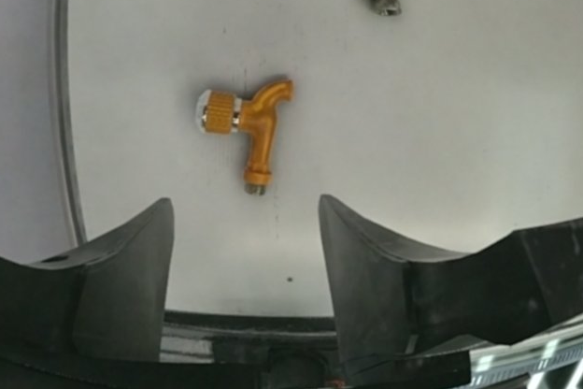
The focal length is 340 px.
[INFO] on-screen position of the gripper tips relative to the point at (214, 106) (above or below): Below
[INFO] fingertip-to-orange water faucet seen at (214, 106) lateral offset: Left: 2.3 cm
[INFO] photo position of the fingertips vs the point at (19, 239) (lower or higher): Higher
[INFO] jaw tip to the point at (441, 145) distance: 25.1 cm
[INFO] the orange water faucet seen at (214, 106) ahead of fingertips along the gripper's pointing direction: 14.2 cm
